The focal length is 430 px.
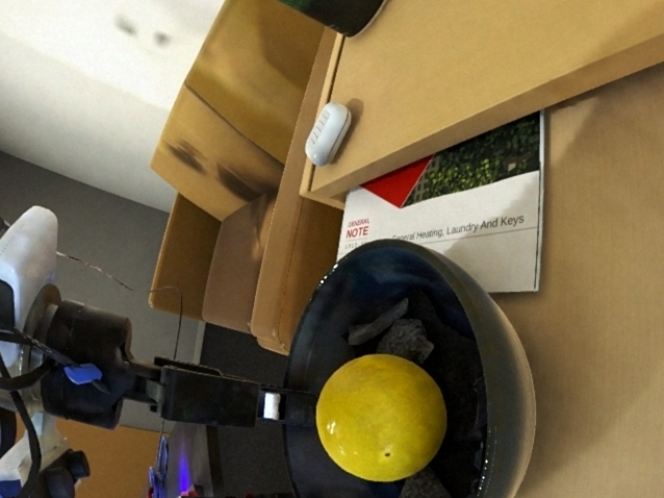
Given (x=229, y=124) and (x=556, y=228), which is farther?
(x=229, y=124)

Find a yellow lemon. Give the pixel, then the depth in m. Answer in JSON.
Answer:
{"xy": [382, 401], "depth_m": 0.187}

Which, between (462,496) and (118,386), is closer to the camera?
(462,496)

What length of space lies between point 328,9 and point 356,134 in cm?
14.3

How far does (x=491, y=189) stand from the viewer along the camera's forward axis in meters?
0.246

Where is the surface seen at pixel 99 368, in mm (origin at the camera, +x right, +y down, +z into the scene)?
(-134, 69, 217)

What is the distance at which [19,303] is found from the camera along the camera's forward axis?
18.4cm

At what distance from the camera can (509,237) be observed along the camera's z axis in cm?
22.7

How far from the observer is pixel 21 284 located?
0.599 ft

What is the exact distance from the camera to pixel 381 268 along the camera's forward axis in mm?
259

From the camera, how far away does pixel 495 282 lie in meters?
0.228

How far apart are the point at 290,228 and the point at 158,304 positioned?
1.600 metres

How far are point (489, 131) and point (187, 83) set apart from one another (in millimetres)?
1080

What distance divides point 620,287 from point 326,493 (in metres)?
0.216

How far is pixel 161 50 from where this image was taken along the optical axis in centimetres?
139.2

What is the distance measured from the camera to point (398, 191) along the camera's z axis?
33.5 centimetres

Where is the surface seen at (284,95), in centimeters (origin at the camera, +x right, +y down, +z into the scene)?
(-11.7, -34.8, 94.6)

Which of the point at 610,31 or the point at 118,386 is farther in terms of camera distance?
the point at 118,386
